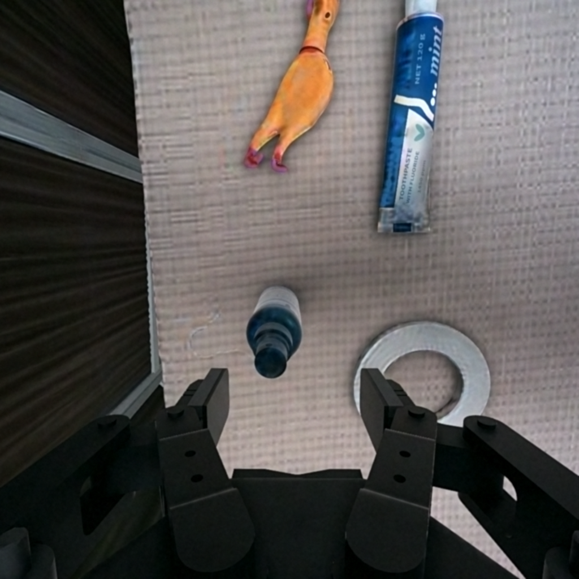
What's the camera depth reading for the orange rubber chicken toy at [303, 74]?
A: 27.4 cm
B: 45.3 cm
A: 27.4 cm

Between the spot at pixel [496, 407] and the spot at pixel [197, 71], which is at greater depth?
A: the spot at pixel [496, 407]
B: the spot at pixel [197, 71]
A: the spot at pixel [496, 407]

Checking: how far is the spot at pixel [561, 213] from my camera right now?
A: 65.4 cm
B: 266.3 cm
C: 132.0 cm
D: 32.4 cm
D: 32.4 cm

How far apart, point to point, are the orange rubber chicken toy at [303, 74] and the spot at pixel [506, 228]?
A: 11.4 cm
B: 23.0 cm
B: 23.0 cm

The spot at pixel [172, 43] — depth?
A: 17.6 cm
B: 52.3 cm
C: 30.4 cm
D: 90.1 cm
C: 30.4 cm

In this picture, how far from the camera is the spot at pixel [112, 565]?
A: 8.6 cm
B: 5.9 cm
B: 5.9 cm

